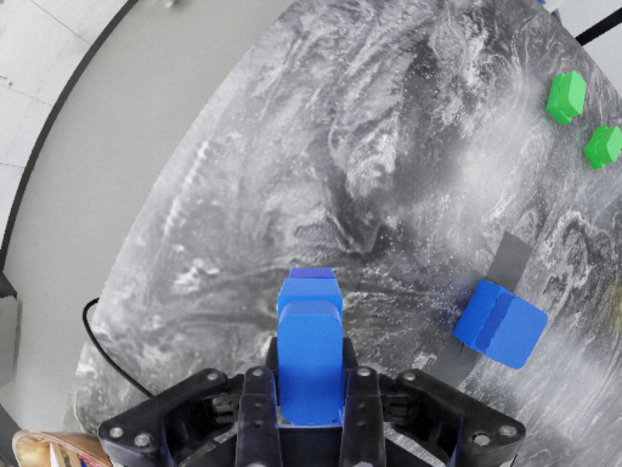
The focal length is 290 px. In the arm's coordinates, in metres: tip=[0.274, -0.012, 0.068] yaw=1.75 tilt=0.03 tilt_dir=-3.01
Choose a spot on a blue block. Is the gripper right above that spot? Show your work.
Blue block: pixel (485, 331)
Going straight down, the gripper lands at: (311, 343)
Error right in the image ~ 0.155 m
Error up in the image ~ -0.023 m, ignoring height (the point only appears above the landing spot because of the viewpoint)
Image right, in the arm's axes = (cos(yaw), sin(yaw)) = (cos(1.75), sin(1.75)) = (-0.178, 0.984)
Image up, in the arm's axes = (-sin(yaw), cos(yaw)) = (-0.984, -0.178)
Move = error right * image right + error up * image up = 0.155 * (-0.178, 0.984) + (-0.023) * (-0.984, -0.178) = (-0.005, 0.157) m
Goal = tip + move = (0.274, -0.012) + (-0.005, 0.157) = (0.269, 0.145) m
Length of the move = sqrt((-0.005)**2 + 0.157**2) = 0.157 m
Lined up (within 0.02 m)? 0.157 >= 0.02, so no
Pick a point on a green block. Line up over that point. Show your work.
Green block: pixel (564, 89)
Going straight down, the gripper lands at: (311, 343)
Error right in the image ~ 0.298 m
Error up in the image ~ 0.234 m
Image right, in the arm's axes = (cos(yaw), sin(yaw)) = (cos(1.75), sin(1.75)) = (-0.178, 0.984)
Image up, in the arm's axes = (-sin(yaw), cos(yaw)) = (-0.984, -0.178)
Move = error right * image right + error up * image up = 0.298 * (-0.178, 0.984) + 0.234 * (-0.984, -0.178) = (-0.283, 0.252) m
Goal = tip + move = (0.274, -0.012) + (-0.283, 0.252) = (-0.009, 0.240) m
Length of the move = sqrt((-0.283)**2 + 0.252**2) = 0.379 m
Lined up to begin with (within 0.02 m)? 0.379 >= 0.02, so no
